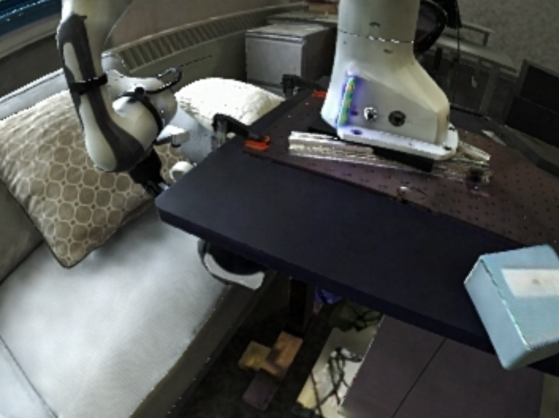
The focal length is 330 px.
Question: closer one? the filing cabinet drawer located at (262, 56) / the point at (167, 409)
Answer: point at (167, 409)

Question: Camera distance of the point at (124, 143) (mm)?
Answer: 432

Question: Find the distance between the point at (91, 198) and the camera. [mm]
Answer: 733

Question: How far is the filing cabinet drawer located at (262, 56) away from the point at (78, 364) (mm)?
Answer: 1790

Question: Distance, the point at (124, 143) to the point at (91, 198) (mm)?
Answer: 396

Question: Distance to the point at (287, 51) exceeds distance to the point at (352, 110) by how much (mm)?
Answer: 1280

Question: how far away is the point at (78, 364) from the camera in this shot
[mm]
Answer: 540

